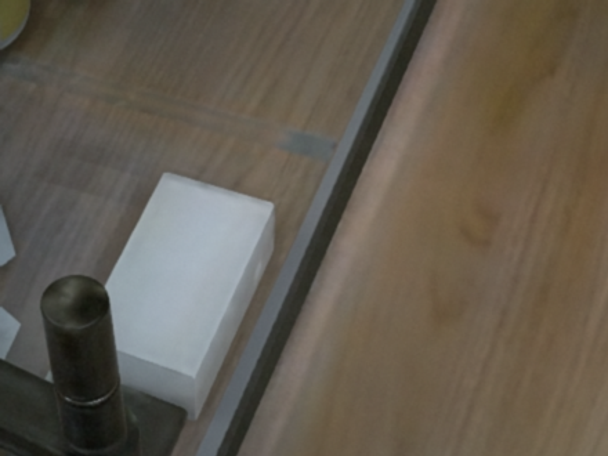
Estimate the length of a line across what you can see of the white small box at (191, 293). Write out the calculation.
Physical size: about 8.6 cm
Edges: (117, 260), (243, 317)
Size in pixels = sqrt((243 - 117)^2 + (317 - 260)^2) = 138 px
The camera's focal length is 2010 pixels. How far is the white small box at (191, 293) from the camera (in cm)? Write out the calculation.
Depth = focal length * physical size / size in pixels = 2010 * 8.6 / 138 = 125.3 cm
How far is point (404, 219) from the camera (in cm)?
126.9
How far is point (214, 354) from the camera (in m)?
1.207
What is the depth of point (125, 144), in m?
1.341
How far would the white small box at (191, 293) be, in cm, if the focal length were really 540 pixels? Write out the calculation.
Depth = focal length * physical size / size in pixels = 540 * 8.6 / 138 = 33.7 cm
